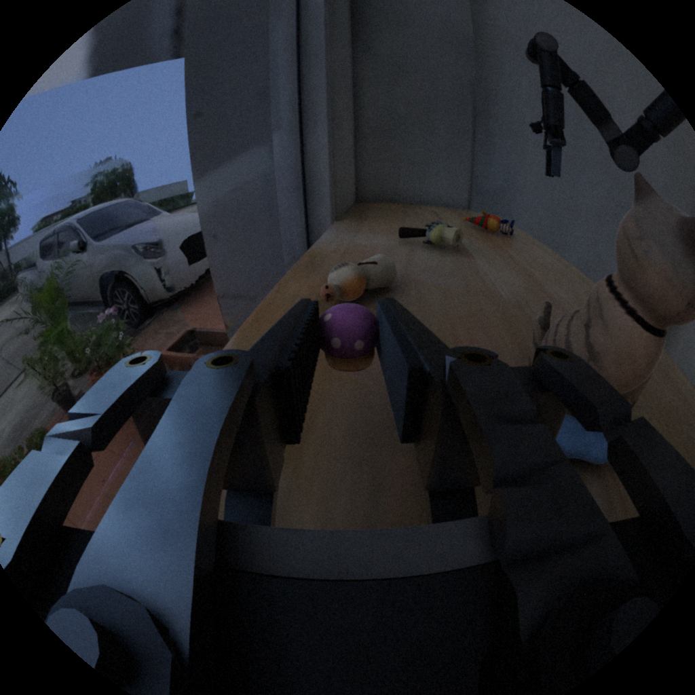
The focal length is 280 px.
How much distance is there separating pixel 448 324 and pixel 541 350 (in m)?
0.14

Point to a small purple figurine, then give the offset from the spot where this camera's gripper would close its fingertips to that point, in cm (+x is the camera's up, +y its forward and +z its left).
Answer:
(358, 342), offset (-0.8, -1.8, -0.3)

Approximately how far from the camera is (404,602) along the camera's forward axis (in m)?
0.01

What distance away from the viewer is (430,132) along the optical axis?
567 millimetres

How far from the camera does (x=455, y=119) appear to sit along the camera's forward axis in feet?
1.74

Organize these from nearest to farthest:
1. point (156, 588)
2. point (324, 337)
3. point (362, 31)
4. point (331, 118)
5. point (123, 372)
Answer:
point (156, 588)
point (123, 372)
point (324, 337)
point (331, 118)
point (362, 31)

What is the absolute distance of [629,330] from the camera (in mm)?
64

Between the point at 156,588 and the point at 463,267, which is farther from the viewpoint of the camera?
the point at 463,267

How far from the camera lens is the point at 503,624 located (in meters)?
0.01

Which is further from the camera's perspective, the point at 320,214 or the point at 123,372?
the point at 320,214

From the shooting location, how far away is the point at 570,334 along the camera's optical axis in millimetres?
88

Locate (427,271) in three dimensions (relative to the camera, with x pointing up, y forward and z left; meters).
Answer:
(0.076, 0.267, -0.080)

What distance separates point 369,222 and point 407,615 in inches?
20.28

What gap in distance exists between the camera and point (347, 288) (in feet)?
0.64

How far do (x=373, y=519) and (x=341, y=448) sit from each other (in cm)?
3.4

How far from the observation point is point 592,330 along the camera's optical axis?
0.262 ft

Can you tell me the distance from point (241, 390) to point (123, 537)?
0.03m

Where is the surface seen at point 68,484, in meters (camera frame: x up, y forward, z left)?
(-0.015, 0.017, 0.031)

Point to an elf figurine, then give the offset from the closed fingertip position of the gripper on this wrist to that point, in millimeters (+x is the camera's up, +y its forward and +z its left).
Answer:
(487, 222), offset (218, 323, -256)
